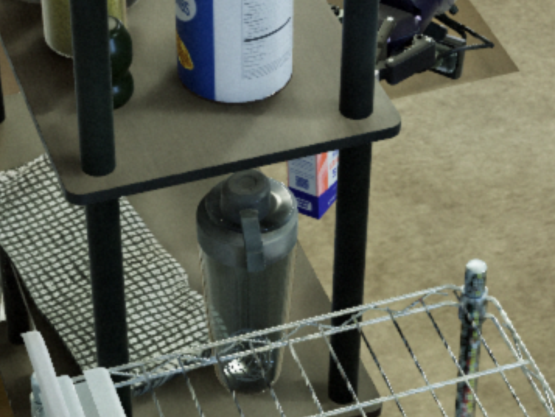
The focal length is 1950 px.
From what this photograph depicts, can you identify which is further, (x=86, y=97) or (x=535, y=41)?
(x=535, y=41)

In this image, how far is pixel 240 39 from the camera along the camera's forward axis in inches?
63.95

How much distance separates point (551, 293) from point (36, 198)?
120.6cm

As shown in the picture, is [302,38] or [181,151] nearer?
[181,151]

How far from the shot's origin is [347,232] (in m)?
1.737

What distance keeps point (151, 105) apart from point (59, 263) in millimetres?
391

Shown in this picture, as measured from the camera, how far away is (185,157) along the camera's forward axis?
1.614m

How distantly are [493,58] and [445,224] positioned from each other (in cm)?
46.7

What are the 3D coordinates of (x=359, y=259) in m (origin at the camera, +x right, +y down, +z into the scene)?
(0.074, 0.046, 1.760)

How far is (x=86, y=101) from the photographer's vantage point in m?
1.545

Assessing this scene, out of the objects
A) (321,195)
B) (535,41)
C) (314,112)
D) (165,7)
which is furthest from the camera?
(535,41)

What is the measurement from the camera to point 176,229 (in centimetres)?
207.1

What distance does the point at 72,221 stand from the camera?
6.755ft

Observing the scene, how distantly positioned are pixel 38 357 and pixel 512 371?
2121 millimetres

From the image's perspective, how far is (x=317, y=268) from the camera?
3115 mm

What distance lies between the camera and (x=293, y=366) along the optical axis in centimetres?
191.9

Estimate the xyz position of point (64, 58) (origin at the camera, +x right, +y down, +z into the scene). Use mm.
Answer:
(-188, -132, 1719)
